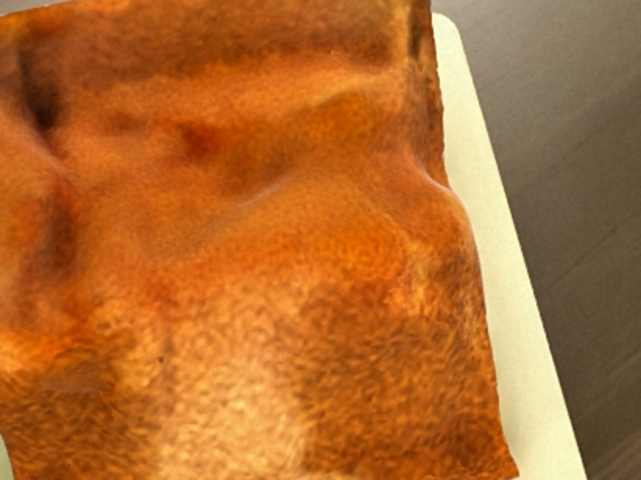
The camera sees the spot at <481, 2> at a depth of 48.8 centimeters.
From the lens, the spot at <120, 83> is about 29.3 centimeters away.
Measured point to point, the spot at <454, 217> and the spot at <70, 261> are 7.6 centimeters apart.
